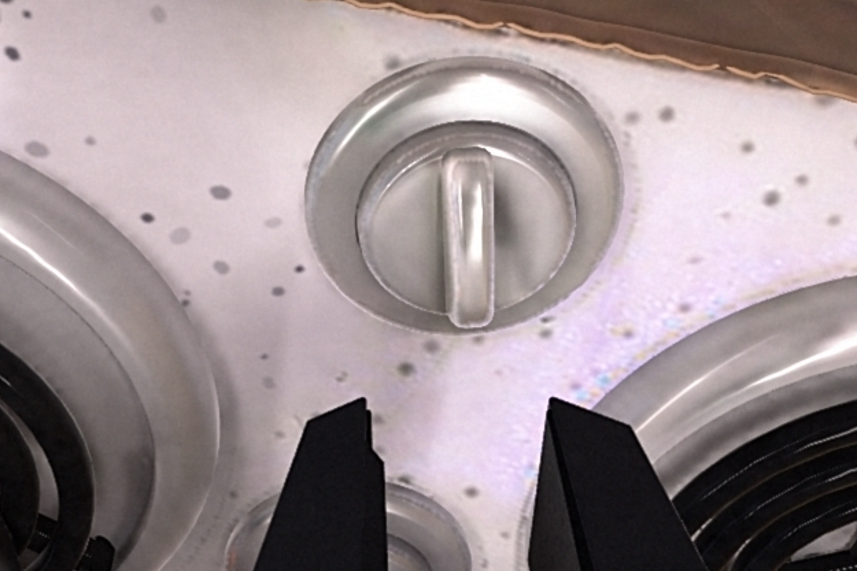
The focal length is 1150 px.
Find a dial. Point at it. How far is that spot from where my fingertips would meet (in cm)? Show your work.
Where the fingertips would meet: pixel (454, 484), depth ≈ 14.7 cm
Dial: pixel (454, 217), depth ≈ 16.8 cm
Forward = object depth − fingertip depth = 16.8 − 14.7 = 2.1 cm
Right of the fingertips ≈ 0.2 cm
Down from the fingertips ≈ -3.6 cm
Distance = √(forward² + right² + down²) = √(2.1² + 0.2² + (-3.6)²) = 4.2 cm
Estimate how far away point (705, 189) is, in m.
0.19
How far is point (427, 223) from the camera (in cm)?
17.8
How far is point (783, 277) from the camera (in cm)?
19.8
